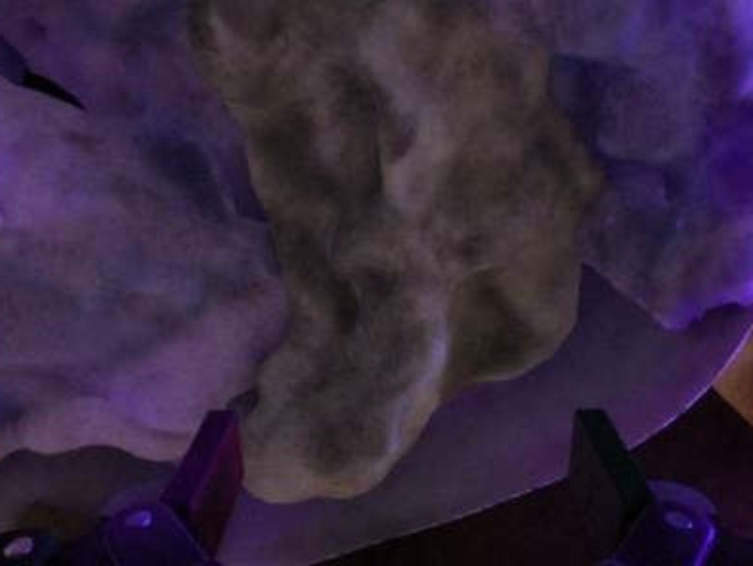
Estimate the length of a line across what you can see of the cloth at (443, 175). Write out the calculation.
Real span ≈ 15.3 cm
Edge pixels: (260, 199), (592, 157)
Span in the image = √((592 - 260)² + (199 - 157)²) = 335 px
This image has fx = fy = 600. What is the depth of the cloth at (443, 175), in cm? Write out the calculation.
Depth = focal length · real span / span in the image = 600 · 15.3 / 335 = 27.4 cm
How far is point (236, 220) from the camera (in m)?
0.291
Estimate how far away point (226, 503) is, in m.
0.143
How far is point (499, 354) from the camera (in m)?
0.291
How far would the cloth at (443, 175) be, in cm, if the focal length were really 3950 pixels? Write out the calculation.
Depth = focal length · real span / span in the image = 3950 · 15.3 / 335 = 180.4 cm
